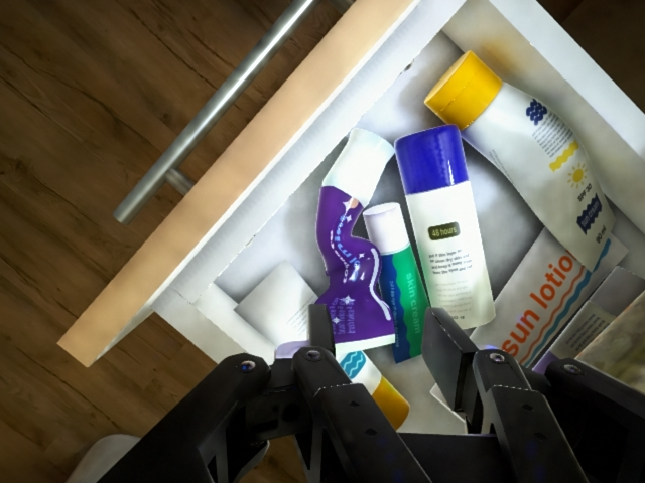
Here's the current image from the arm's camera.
estimated 3D distance, the white bottle at (462,247) to the purple tube at (345,271) - 0.067 meters
shallower of the white tube at (524,131) and the spot at (99,18) - the white tube at (524,131)
estimated depth of the purple tube at (345,271) - 0.246 meters
the white bottle at (462,247) vs the spot at (183,108) farther - the spot at (183,108)
front-most of the spot at (33,306), the spot at (551,394) - the spot at (551,394)
